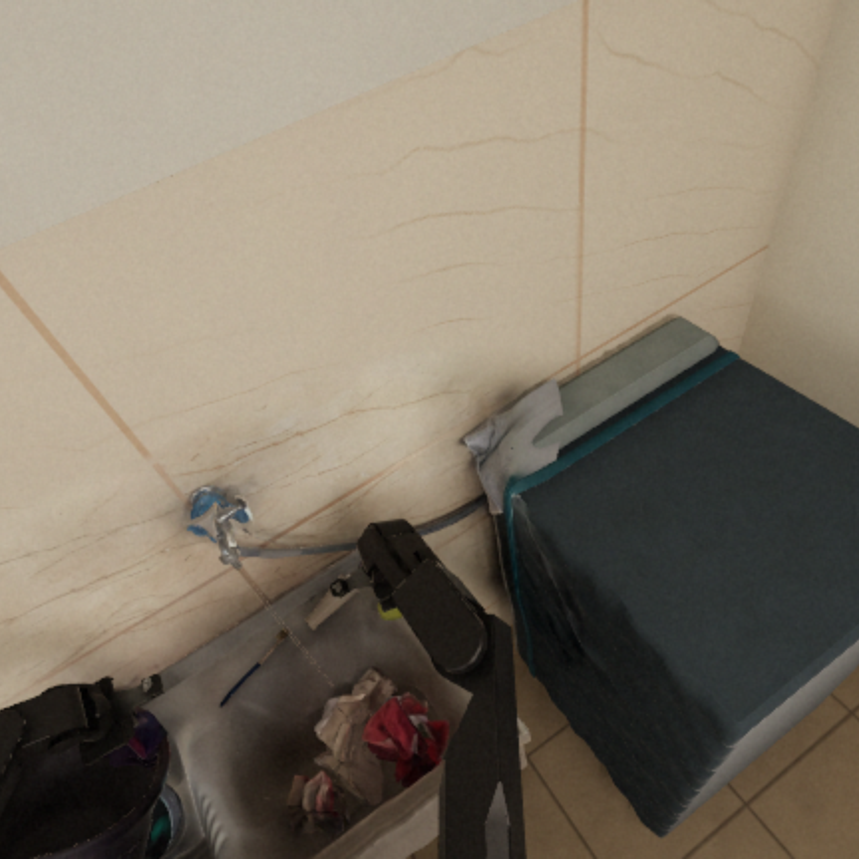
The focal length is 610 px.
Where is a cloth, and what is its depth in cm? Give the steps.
Pixel: (331, 808)
Endpoints: (288, 807), (345, 802)
Apparent size = √((345 − 288)² + (807 − 802)²) = 57 px
True size ≈ 10.8 cm
Distance = focal length × true size / apparent size = 610 × 10.8 / 57 = 115.6 cm
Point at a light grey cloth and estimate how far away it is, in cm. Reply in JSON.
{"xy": [492, 484], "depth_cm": 128.5}
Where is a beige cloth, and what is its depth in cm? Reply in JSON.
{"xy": [372, 688], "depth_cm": 127.8}
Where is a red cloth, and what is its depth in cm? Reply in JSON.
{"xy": [402, 744], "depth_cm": 116.8}
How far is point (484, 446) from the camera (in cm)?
130.2
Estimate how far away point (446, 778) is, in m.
0.732
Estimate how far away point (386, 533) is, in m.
0.998
